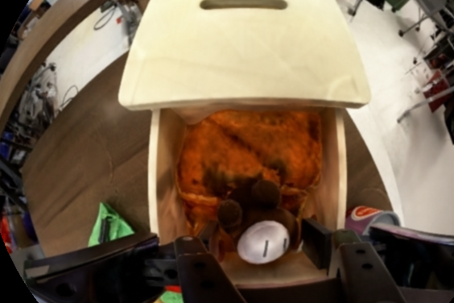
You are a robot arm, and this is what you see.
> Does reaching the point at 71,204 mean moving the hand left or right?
I'd say left.
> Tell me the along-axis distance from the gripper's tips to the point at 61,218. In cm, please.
Approx. 6.7 cm.
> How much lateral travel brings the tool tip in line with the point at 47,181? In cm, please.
It comes to 36.7 cm left.
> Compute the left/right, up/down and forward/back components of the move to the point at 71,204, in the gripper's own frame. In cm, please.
It's 28.0 cm left, 2.2 cm down and 6.7 cm forward.
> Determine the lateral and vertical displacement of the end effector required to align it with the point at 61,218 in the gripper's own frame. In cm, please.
31.9 cm left and 5.5 cm down.
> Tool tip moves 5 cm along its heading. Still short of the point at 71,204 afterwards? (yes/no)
Yes.
